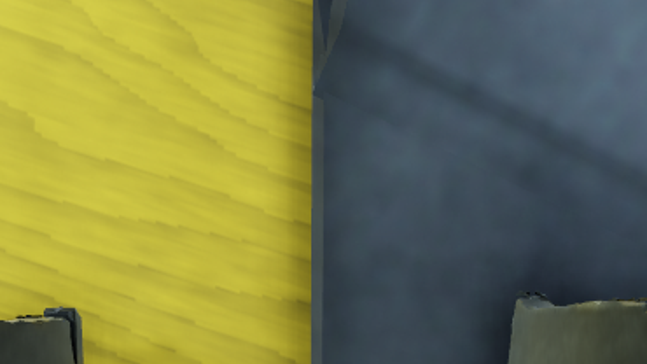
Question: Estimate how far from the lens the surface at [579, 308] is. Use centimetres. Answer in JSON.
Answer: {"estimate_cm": 6.0}

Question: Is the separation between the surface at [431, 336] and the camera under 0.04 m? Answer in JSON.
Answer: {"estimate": false}

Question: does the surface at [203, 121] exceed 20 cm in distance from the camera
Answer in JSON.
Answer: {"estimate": false}

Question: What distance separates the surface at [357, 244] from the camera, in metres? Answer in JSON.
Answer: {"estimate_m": 0.083}

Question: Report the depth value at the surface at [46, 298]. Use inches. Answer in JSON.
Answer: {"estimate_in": 3.7}

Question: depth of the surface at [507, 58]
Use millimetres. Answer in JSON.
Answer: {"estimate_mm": 78}

